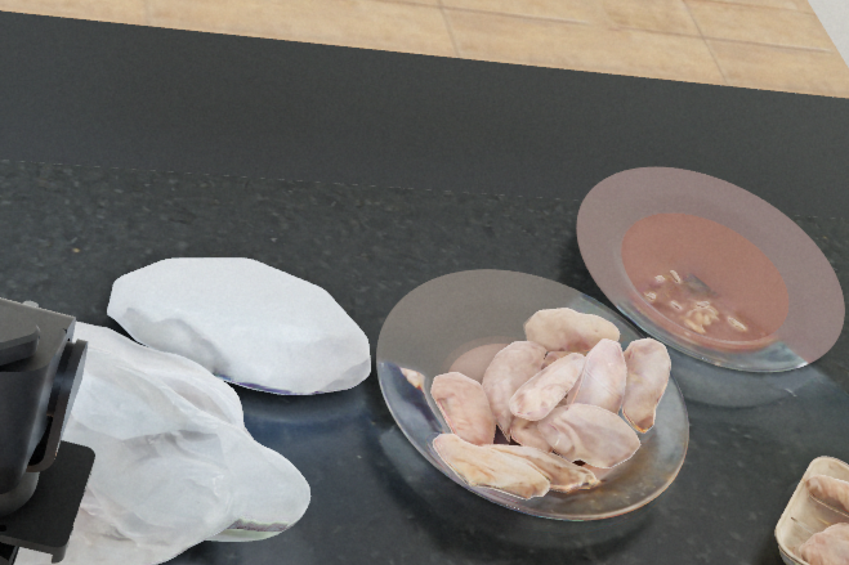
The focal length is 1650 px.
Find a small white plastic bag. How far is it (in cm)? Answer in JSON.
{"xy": [257, 332], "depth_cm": 110.4}
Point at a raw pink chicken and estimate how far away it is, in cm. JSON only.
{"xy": [470, 422], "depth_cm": 113.6}
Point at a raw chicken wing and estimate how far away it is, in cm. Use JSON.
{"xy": [566, 434], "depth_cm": 113.1}
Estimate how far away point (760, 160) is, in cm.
152.4
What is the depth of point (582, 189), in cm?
140.7
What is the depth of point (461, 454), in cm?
108.7
